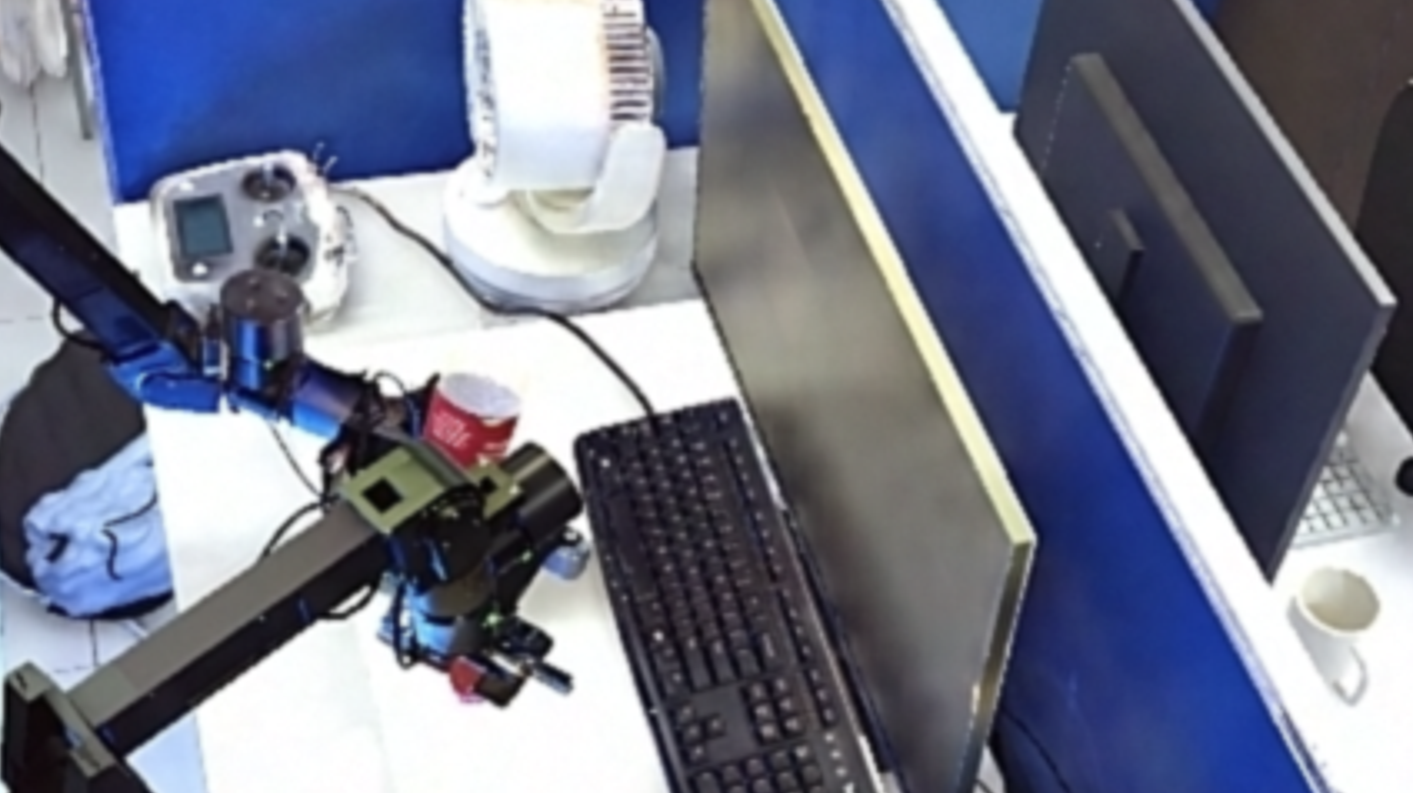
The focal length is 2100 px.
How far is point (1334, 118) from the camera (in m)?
2.15
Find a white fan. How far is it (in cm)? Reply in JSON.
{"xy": [544, 221], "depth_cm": 197.3}
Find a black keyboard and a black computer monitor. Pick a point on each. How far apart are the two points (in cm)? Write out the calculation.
Black keyboard: at (708, 708), depth ≈ 162.9 cm
Black computer monitor: at (914, 594), depth ≈ 136.3 cm
Gap across the image ≈ 20.2 cm
Depth gap = 162.9 − 136.3 = 26.6 cm
Total distance = √(gap across the image² + depth gap²) = √(20.2² + 26.6²) = 33.4 cm
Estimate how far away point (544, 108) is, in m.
1.83
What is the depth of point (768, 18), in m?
1.46
